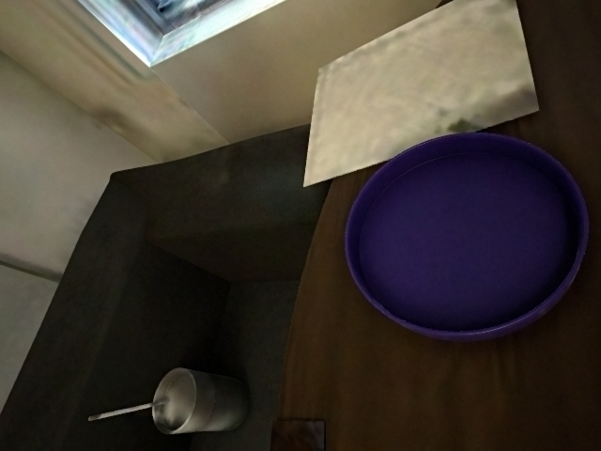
### depth check: the white rectangular sheet near 404,101 vs the purple jar lid near 456,254, which is farther
The white rectangular sheet.

### depth check: pixel 473,258 vs pixel 136,240, which is farther
Pixel 136,240.

### depth check: pixel 597,67 vs pixel 268,80, which is farther
Pixel 268,80.

### depth check: pixel 135,412 vs pixel 22,210, which is farther
Pixel 22,210.

### Compute the depth of pixel 475,12 in camera coordinates.
Around 211 mm.

### Please give distance of the white rectangular sheet near 404,101 from the purple jar lid near 456,254.
Around 102 mm.

### Can you measure pixel 475,12 to pixel 473,258?
Around 155 mm.

### Any idea how far pixel 268,80 is from pixel 136,240?
Around 563 mm.

